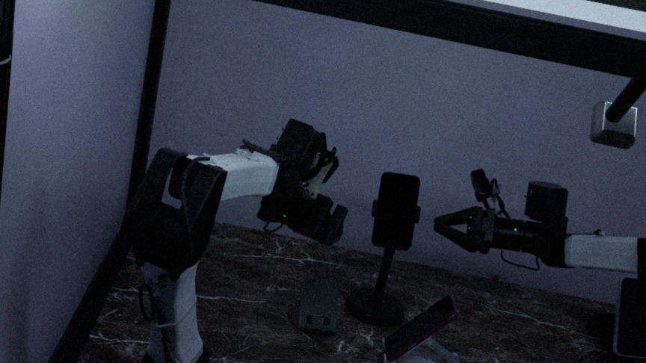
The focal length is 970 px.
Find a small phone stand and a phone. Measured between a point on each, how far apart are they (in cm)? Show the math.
Small phone stand: pixel (318, 294), depth ≈ 174.6 cm
Phone: pixel (431, 324), depth ≈ 165.2 cm
Gap in the image plane ≈ 18.9 cm
Depth gap = 174.6 − 165.2 = 9.4 cm
Total distance = √(gap in the image plane² + depth gap²) = √(18.9² + 9.4²) = 21.1 cm
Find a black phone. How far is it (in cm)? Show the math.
Pixel: (401, 187)
Edges: (376, 208), (414, 214)
Size in the image = √((414 − 376)² + (214 − 208)²) = 38 px
True size ≈ 6.9 cm
Depth = focal length × true size / size in the image = 970 × 6.9 / 38 = 176.1 cm
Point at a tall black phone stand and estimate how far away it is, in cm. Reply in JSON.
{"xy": [381, 302], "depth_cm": 183.7}
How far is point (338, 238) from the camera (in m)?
1.579
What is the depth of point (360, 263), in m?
2.017
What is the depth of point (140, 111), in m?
2.007
